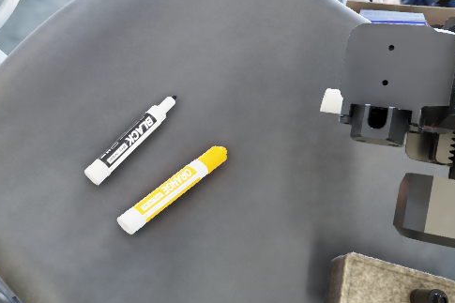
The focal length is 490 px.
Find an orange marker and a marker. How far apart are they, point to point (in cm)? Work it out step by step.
Orange marker: at (130, 219), depth ≈ 43.9 cm
Marker: at (113, 151), depth ≈ 46.3 cm
Gap in the image plane ≈ 6.3 cm
Depth gap = 46.3 - 43.9 = 2.4 cm
Straight-line distance = sqrt(gap in the image plane^2 + depth gap^2) = sqrt(6.3^2 + 2.4^2) = 6.7 cm
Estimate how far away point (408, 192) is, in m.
0.295
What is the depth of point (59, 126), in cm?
49.0
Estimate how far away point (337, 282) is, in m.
0.407
